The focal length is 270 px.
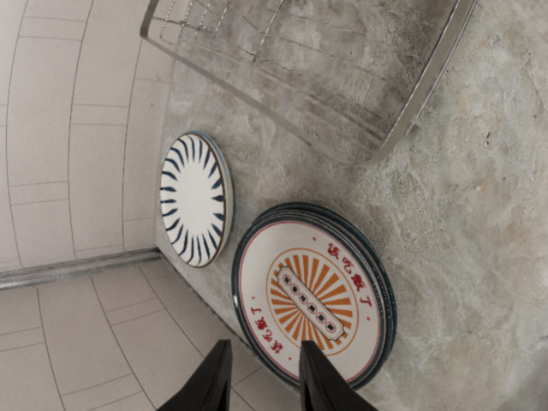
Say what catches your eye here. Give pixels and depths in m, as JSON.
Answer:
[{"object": "white plate", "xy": [293, 269], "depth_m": 0.253}, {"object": "dish rack", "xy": [444, 39], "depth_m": 0.081}]

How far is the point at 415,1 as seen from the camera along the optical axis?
6.60 inches

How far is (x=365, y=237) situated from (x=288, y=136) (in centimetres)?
14.0

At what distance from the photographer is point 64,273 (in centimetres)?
44.0

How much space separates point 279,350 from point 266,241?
12.7 cm

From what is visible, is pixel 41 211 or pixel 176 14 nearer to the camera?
pixel 41 211

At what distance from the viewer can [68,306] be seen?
386 mm

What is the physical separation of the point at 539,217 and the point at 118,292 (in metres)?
0.646

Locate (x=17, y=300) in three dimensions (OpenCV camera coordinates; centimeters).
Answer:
(-50.3, 18.7, 33.0)

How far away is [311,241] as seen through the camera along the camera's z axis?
0.231m

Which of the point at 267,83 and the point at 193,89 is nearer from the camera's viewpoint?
the point at 267,83

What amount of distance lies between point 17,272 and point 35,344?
0.181 metres

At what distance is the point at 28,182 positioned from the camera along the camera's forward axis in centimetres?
35.5

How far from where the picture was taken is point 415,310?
0.203 meters

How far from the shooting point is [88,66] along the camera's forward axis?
36.7cm

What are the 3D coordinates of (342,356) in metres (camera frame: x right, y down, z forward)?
(0.063, 0.140, 0.216)

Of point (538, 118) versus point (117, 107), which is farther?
point (117, 107)

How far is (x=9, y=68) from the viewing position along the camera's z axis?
254mm
